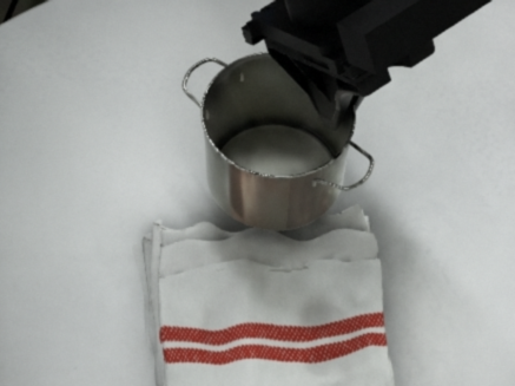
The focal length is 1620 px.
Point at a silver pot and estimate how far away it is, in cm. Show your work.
Location: (263, 170)
Edge pixels: (259, 53), (304, 225)
Size in the image = √((304 − 259)² + (225 − 53)²) = 178 px
Actual size ≈ 11.1 cm
Distance from the camera = focal length × actual size ÷ size in the image = 1620 × 11.1 ÷ 178 = 101.0 cm
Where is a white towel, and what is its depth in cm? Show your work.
Location: (226, 305)
Edge pixels: (151, 352), (382, 316)
Size in the image = √((382 − 151)² + (352 − 316)²) = 234 px
Actual size ≈ 14.7 cm
Distance from the camera = focal length × actual size ÷ size in the image = 1620 × 14.7 ÷ 234 = 101.8 cm
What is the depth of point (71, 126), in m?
1.10
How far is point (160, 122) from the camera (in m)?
1.11
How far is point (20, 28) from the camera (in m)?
1.14
